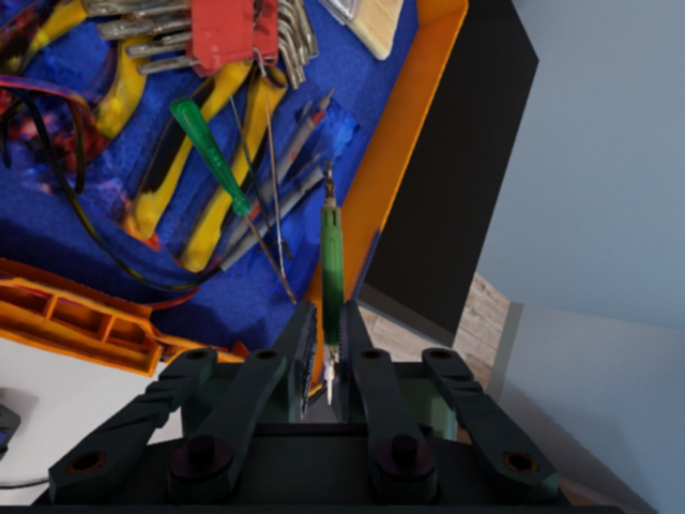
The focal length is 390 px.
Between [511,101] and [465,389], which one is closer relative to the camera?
[465,389]

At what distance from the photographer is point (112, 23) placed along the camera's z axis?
180 millimetres

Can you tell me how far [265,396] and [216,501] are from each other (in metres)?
0.03

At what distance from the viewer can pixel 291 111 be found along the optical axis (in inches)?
10.58

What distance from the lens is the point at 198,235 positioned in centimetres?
21.6

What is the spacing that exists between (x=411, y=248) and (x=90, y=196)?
1.220 ft

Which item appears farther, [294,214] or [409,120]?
[409,120]

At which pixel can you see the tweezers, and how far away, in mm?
(260, 194), 244 mm

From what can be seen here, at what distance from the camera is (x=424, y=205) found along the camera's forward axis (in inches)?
19.95

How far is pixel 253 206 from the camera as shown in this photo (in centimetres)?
24.7

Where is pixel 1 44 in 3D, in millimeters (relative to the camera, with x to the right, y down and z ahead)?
(-142, -88, 162)

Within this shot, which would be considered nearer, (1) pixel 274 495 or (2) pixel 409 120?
(1) pixel 274 495

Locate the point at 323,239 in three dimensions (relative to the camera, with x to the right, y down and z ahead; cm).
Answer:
(-0.9, -0.8, 18.0)

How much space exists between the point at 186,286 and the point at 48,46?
0.13 meters

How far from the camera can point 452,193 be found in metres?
0.55

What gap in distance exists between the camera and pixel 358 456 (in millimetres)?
76

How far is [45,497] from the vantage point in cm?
6.5

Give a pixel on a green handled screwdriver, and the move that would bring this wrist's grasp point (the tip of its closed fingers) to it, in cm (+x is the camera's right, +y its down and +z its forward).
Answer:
(217,164), offset (-6.3, -8.5, 2.8)

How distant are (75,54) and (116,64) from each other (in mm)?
17
